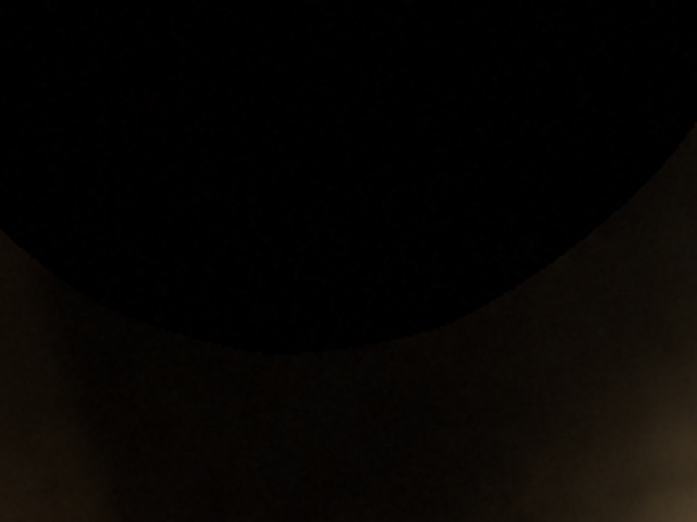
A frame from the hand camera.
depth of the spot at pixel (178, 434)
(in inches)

0.7 in

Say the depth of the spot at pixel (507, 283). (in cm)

9.4 cm

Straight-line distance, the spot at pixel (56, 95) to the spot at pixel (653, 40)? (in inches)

2.1 in

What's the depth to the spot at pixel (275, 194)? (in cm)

9.6 cm

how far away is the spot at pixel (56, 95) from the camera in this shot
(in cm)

8.2 cm

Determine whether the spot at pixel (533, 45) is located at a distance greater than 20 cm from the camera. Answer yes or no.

no

